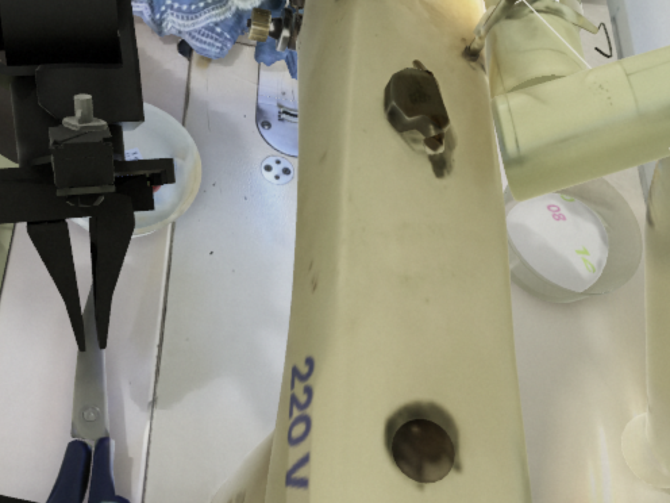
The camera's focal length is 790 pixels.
What depth does the camera see the surface at [453, 336] at in inches? 12.1 inches
Which one's nearer, the surface at [634, 145] or the surface at [45, 18]? The surface at [634, 145]
Depth reading at the surface at [314, 427] in inches? 11.6 inches
Compute the depth of the surface at [349, 353] in camera coordinates. In inches, please. 11.7 inches
What is the distance between the camera and the surface at [93, 275] in inches? 17.3 inches
How far away from the viewer does the surface at [243, 172] sit in inches? 22.7 inches
If you stretched a string from the surface at [349, 353] straight to the surface at [453, 336], how long would it be in inches? 1.6 inches
